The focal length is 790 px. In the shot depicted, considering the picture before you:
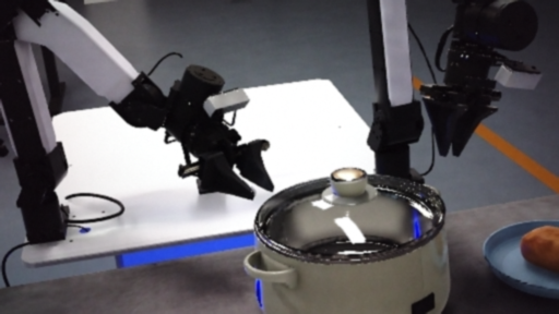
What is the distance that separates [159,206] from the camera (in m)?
1.377

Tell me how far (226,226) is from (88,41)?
14.51 inches

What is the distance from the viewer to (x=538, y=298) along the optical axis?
102.5cm

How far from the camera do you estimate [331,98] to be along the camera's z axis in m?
1.826

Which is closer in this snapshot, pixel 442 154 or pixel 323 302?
pixel 323 302

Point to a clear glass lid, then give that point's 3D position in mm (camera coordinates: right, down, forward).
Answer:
[381, 210], at (122, 64, 939)

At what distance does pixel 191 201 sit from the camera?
1387 mm

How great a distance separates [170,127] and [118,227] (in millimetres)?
234

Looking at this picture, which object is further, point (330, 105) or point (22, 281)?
point (22, 281)

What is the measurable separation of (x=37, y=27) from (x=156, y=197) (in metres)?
0.395

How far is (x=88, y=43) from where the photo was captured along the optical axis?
1.148 m

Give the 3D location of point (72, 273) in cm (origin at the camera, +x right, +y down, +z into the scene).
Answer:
(-72.8, 40.9, 277.7)

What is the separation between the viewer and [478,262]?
112.3 centimetres

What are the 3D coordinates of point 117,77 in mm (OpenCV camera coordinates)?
(-240, -117, 1166)

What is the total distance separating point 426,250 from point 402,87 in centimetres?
43.4

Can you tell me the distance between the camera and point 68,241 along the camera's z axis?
128.5 centimetres

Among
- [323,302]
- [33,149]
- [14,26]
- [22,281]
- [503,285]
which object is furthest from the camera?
[22,281]

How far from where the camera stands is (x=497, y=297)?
3.397 feet
